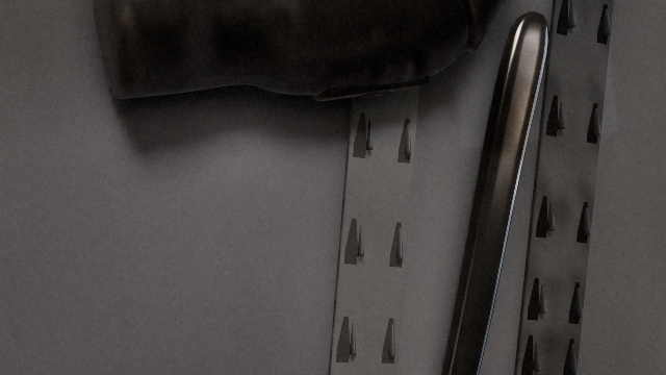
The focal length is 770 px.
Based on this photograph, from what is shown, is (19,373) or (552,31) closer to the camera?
(19,373)

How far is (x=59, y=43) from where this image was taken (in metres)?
0.180

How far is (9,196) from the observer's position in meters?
0.176

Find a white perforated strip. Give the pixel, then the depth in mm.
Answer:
(385, 244), 202 mm

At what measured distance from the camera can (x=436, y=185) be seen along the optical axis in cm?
21.0

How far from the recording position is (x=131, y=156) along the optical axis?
0.605 feet

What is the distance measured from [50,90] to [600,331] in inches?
6.45

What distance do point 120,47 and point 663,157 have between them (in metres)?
0.163

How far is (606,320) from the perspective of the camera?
22.6cm

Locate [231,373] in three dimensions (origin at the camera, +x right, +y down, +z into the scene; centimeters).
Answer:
(-2.5, 4.6, 19.1)

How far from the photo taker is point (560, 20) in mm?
220

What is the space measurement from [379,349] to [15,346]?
8.8 cm

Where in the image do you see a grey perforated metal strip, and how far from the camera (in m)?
(549, 297), 0.218 m

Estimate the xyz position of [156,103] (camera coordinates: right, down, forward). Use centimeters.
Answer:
(-4.2, -2.0, 18.6)

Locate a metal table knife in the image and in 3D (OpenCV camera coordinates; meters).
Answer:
[497,150], at (0.045, -0.010, 0.209)

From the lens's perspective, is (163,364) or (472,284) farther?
(472,284)

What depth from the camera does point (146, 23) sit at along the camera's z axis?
0.157 m

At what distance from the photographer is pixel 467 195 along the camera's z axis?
21.2 centimetres

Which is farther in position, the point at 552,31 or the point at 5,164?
the point at 552,31

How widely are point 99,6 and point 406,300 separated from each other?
10.6 cm
